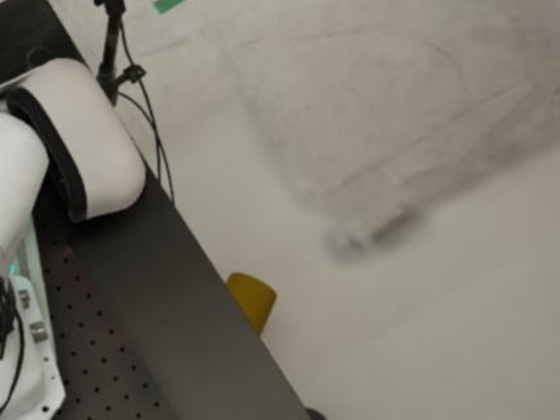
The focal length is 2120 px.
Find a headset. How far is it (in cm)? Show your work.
Pixel: (117, 179)
Edge pixels: (21, 75), (130, 205)
Apparent size = sqrt((130 - 21)**2 + (205 - 75)**2) = 170 px
Actual size ~ 19.7 cm
Depth = focal length * actual size / apparent size = 2120 * 19.7 / 170 = 245.7 cm
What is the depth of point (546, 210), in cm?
337.0
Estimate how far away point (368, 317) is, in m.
3.286
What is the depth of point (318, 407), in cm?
323.2
